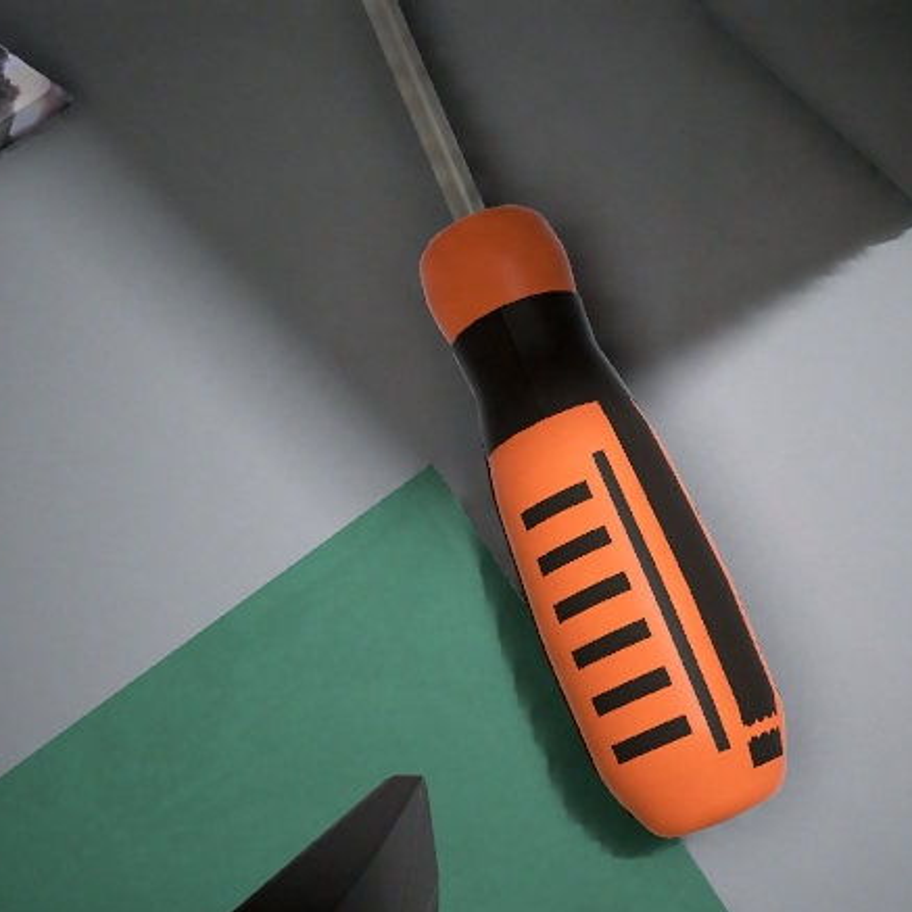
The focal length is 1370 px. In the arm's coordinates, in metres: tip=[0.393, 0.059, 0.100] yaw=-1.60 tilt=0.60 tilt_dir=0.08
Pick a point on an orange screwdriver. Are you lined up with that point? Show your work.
Orange screwdriver: at (520, 351)
Spot straight below the gripper: (756, 743)
Offset right in the picture ~ -0.036 m
Offset up in the picture ~ 0.060 m
Picture right, in the arm's axes = (cos(yaw), sin(yaw)) = (cos(-1.60), sin(-1.60)) = (-0.029, -1.000)
Picture up, in the arm's axes = (-sin(yaw), cos(yaw)) = (1.000, -0.029)
Move = offset right * picture right + offset up * picture up = -0.036 * (-0.029, -1.000) + 0.060 * (1.000, -0.029) = (0.061, 0.034) m
New position = tip + move = (0.393, 0.059) + (0.061, 0.034) = (0.454, 0.093) m
Length of the move = sqrt(0.061**2 + 0.034**2) = 0.070 m
Lined up (within 0.02 m)? 0.070 >= 0.02, so no
